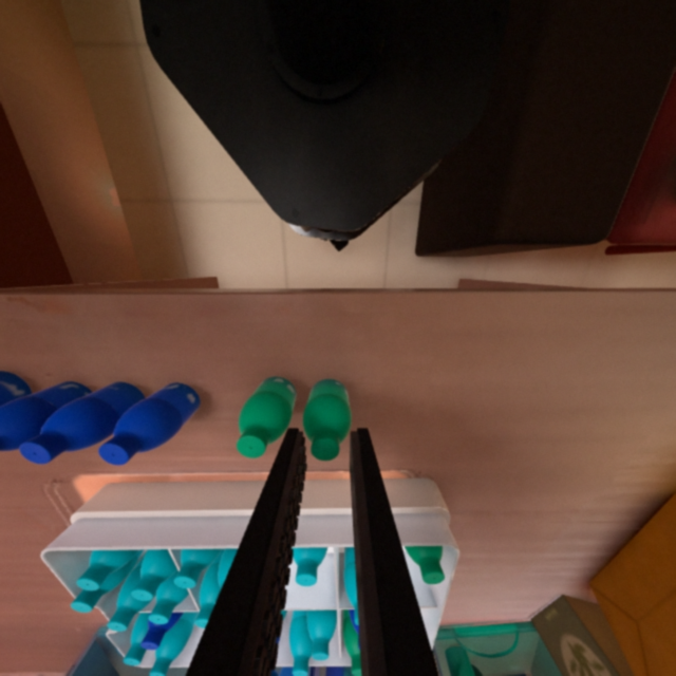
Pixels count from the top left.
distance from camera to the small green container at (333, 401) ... 10.0 centimeters
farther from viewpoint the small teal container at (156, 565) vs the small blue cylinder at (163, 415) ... The small teal container
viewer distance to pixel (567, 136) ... 32.1 centimeters
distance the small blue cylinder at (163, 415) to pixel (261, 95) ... 49.3 centimeters
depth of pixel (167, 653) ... 16.5 centimeters
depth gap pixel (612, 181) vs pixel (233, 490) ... 19.7 centimeters
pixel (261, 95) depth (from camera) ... 32.9 centimeters
